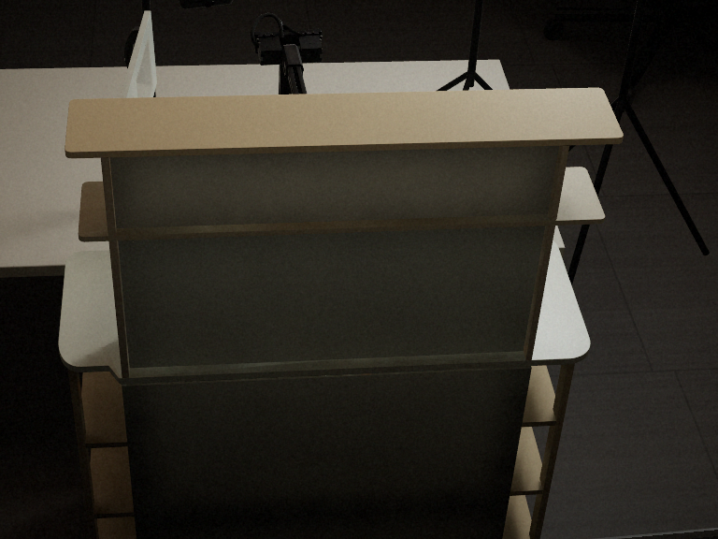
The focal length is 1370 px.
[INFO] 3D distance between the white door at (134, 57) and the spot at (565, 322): 0.76 m
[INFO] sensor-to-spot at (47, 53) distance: 3.69 m
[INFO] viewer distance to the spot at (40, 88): 2.77 m
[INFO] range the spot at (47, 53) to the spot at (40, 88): 0.97 m
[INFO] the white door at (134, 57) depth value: 1.93 m
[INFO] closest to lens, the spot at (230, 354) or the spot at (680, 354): The spot at (230, 354)
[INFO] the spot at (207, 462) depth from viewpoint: 2.11 m
